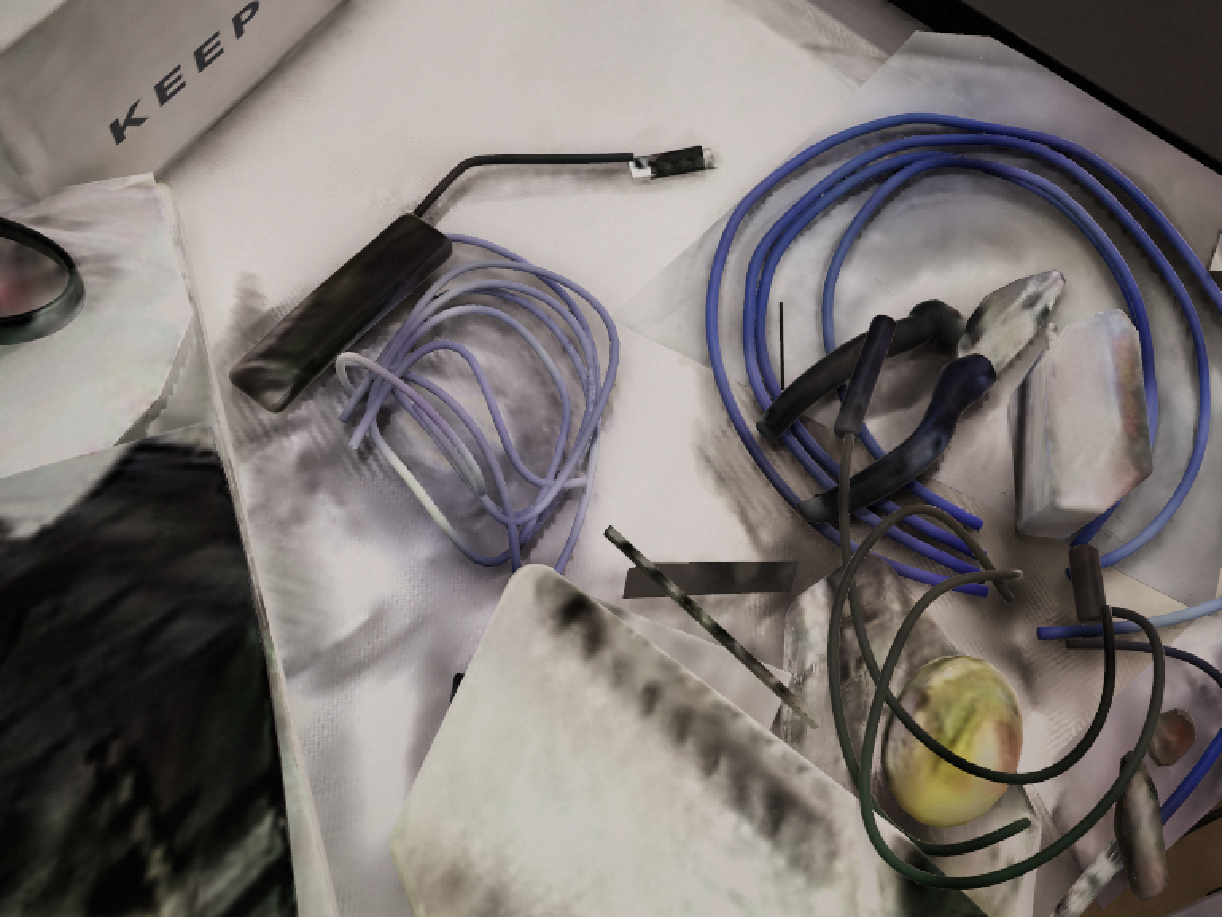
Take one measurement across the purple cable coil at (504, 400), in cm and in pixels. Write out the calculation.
Physical size ≈ 10.9 cm
Opposite edges: (420, 500), (593, 295)
Size in the image = sqrt((593 - 420)^2 + (500 - 295)^2) = 268 px
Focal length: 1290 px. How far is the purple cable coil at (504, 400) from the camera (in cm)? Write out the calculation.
Distance = focal length * physical size / size in the image = 1290 * 10.9 / 268 = 52.5 cm
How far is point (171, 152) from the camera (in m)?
0.529
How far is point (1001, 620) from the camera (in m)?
0.508
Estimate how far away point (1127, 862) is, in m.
0.445
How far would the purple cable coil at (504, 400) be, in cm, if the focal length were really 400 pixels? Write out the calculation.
Distance = focal length * physical size / size in the image = 400 * 10.9 / 268 = 16.3 cm
